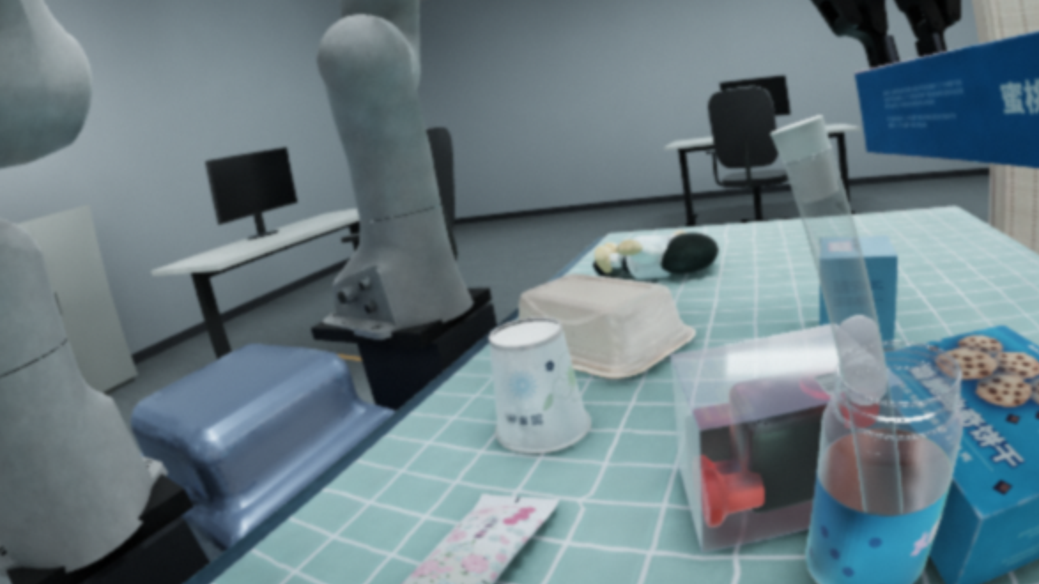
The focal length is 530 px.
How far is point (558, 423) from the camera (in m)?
0.36
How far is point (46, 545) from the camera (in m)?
0.20
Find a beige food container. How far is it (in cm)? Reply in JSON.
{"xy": [597, 322], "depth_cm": 46.5}
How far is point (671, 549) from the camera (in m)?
0.24
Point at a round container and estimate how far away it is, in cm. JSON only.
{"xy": [901, 448], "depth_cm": 15.1}
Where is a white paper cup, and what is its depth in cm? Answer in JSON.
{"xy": [531, 368], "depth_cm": 34.9}
